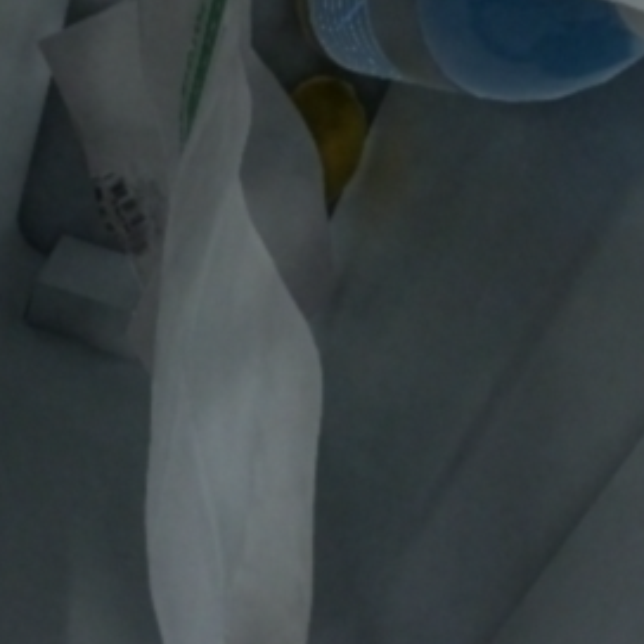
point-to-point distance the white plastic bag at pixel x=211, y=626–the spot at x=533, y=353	130 mm
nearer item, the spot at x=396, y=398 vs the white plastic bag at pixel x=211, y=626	the white plastic bag at pixel x=211, y=626
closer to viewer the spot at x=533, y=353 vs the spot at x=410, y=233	the spot at x=533, y=353
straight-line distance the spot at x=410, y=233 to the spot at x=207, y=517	227 mm
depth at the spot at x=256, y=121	346 mm
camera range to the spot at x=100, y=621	216 mm
